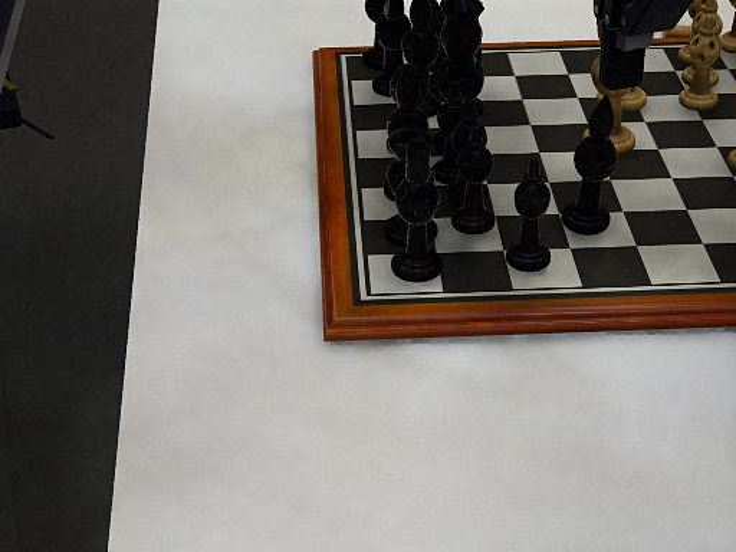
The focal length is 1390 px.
What's the z-distance of the small tan pawn at 710,51 from the camera?
94.9 cm.

Compute the norm of the vector from the black rook at 421,262 to the spot at pixel 447,220.
6.6 cm.

Determine the distance from the spot at pixel 523,222 to the small tan pawn at 710,51.
24.5 cm.

Seen from the camera, which is farther off, the spot at pixel 546,158 or the black rook at 421,262?
The spot at pixel 546,158.

